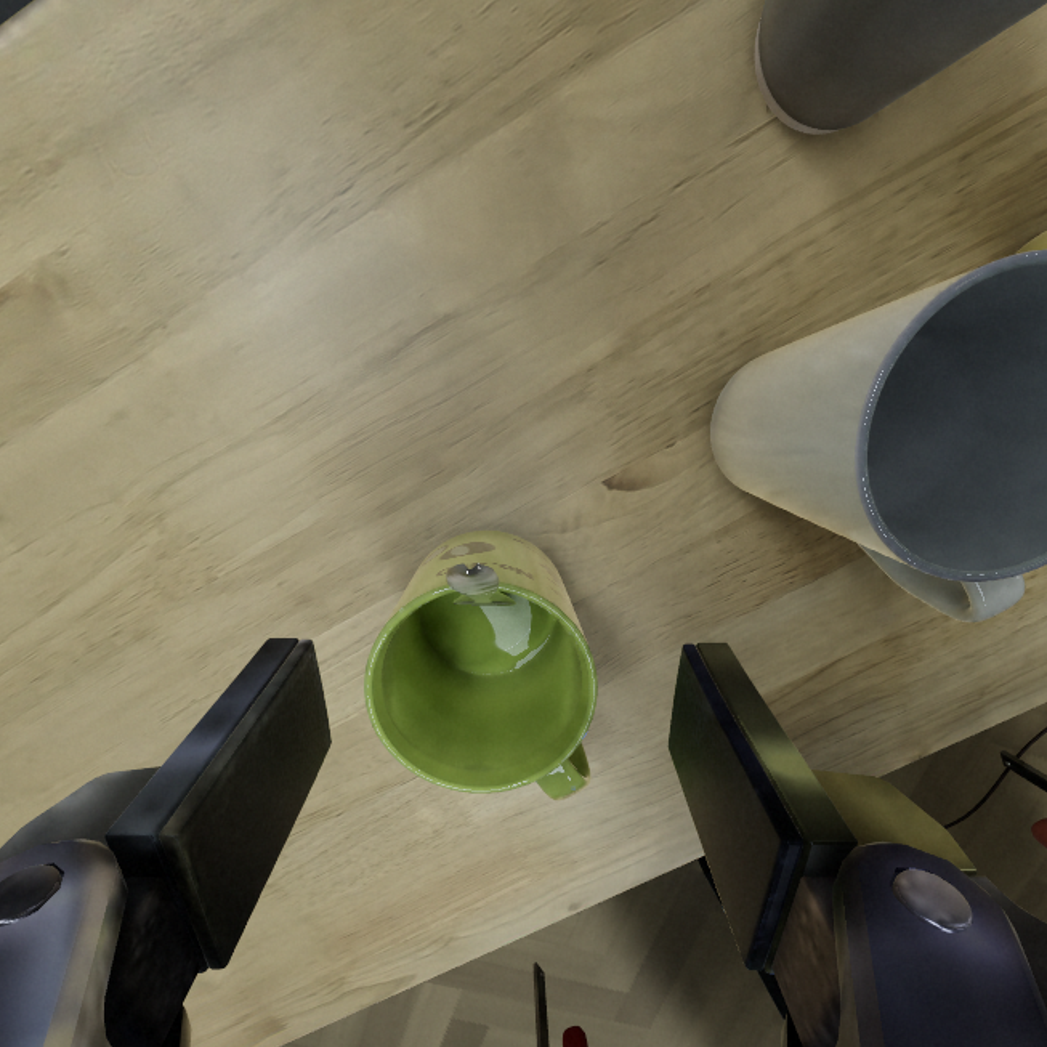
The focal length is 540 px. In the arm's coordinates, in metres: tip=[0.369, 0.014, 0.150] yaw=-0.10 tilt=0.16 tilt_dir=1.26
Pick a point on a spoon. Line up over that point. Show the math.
Spoon: pixel (481, 579)
Where the gripper would land: (500, 506)
Gap right in the image ≈ -0.004 m
Gap up in the image ≈ 0.008 m (measured parallel to the ground, though from here the point appears below the landing spot)
Image right, in the arm's axes = (cos(yaw), sin(yaw)) = (cos(-0.10), sin(-0.10)) = (0.995, -0.100)
Image up, in the arm's axes = (-sin(yaw), cos(yaw)) = (0.100, 0.995)
Move = gap right * image right + gap up * image up = -0.004 * (0.995, -0.100) + 0.008 * (0.100, 0.995) = (-0.003, 0.008) m
Target = tip + move = (0.369, 0.014) + (-0.003, 0.008) = (0.366, 0.022) m
Distance to move = sqrt((-0.003)^2 + 0.008^2) = 0.009 m
Lined up before moving (within 0.02 m)? 0.009 < 0.02, so yes
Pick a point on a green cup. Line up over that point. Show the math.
Green cup: pixel (517, 699)
Where the gripper would land: (500, 506)
Gap right in the image ≈ 0.008 m
Gap up in the image ≈ -0.090 m
Image right, in the arm's axes = (cos(yaw), sin(yaw)) = (cos(-0.10), sin(-0.10)) = (0.995, -0.100)
Image up, in the arm's axes = (-sin(yaw), cos(yaw)) = (0.100, 0.995)
Move = gap right * image right + gap up * image up = 0.008 * (0.995, -0.100) + (-0.090) * (0.100, 0.995) = (-0.001, -0.090) m
Target = tip + move = (0.369, 0.014) + (-0.001, -0.090) = (0.368, -0.076) m
Distance to move = sqrt((-0.001)^2 + (-0.090)^2) = 0.090 m
Lined up before moving (within 0.02 m)? 0.090 >= 0.02, so no
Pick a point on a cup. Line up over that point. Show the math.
Cup: pixel (990, 449)
Where the gripper would land: (500, 506)
Gap right in the image ≈ 0.172 m
Gap up in the image ≈ 0.033 m
Image right, in the arm's axes = (cos(yaw), sin(yaw)) = (cos(-0.10), sin(-0.10)) = (0.995, -0.100)
Image up, in the arm's axes = (-sin(yaw), cos(yaw)) = (0.100, 0.995)
Move = gap right * image right + gap up * image up = 0.172 * (0.995, -0.100) + 0.033 * (0.100, 0.995) = (0.174, 0.016) m
Target = tip + move = (0.369, 0.014) + (0.174, 0.016) = (0.543, 0.030) m
Distance to move = sqrt(0.174^2 + 0.016^2) = 0.175 m
Lined up before moving (within 0.02 m)? 0.175 >= 0.02, so no
